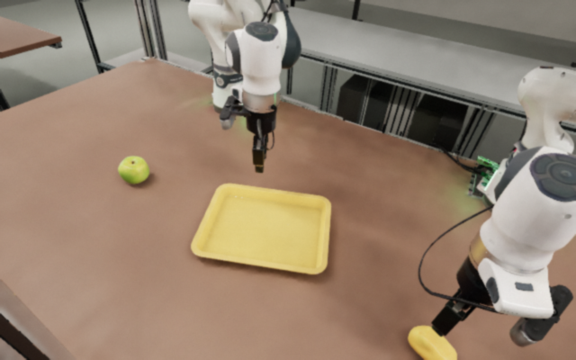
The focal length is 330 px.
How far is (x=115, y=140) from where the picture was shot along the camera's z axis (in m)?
1.178

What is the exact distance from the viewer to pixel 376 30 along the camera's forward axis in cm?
233.0

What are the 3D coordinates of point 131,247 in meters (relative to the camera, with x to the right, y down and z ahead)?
(-0.393, 0.171, 0.838)

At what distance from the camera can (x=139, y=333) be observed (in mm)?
681

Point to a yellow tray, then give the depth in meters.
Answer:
[280,229], 0.905 meters

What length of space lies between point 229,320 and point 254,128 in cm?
43.7

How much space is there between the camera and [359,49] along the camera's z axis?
2.022 m

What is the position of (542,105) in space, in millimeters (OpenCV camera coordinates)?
(610, -178, 800)

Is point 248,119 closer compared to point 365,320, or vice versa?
point 365,320

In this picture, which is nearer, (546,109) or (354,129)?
(546,109)

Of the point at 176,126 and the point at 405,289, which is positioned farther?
the point at 176,126

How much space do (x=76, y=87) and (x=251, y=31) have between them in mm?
1158

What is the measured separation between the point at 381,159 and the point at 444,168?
0.710ft

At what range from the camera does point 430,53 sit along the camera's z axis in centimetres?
203.0

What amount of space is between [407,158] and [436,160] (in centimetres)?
10.7

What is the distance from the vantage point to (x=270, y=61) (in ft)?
2.280

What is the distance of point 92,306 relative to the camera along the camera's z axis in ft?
2.356

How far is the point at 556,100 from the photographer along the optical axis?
0.776 meters

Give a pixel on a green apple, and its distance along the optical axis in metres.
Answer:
(133, 167), 0.974 metres
